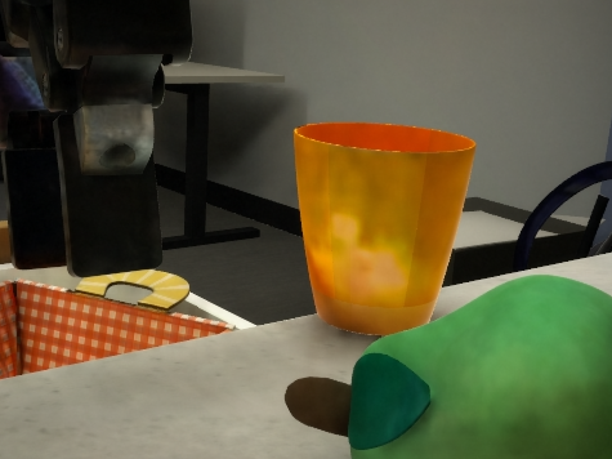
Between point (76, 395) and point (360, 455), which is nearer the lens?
point (360, 455)
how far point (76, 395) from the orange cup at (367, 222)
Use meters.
0.131 m
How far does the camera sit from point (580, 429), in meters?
0.218 m
